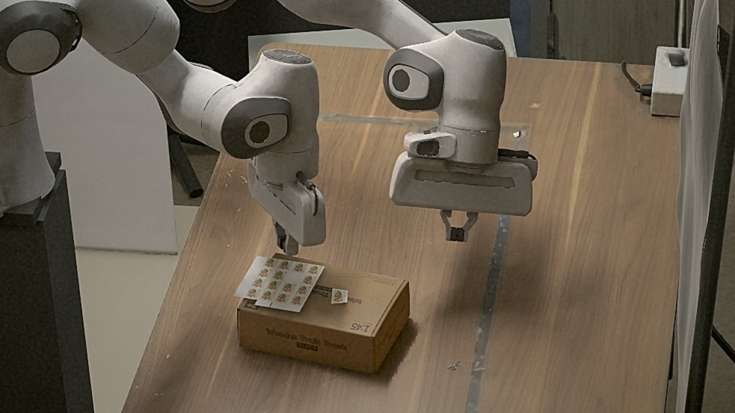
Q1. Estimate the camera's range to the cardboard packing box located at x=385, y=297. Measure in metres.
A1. ~3.76 meters

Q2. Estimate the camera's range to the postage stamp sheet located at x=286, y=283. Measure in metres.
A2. ~3.79 meters

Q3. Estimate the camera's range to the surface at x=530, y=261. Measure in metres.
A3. ~3.94 meters

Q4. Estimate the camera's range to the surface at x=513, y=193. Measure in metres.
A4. ~3.77 meters

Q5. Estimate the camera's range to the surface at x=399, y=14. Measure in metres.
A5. ~3.89 meters

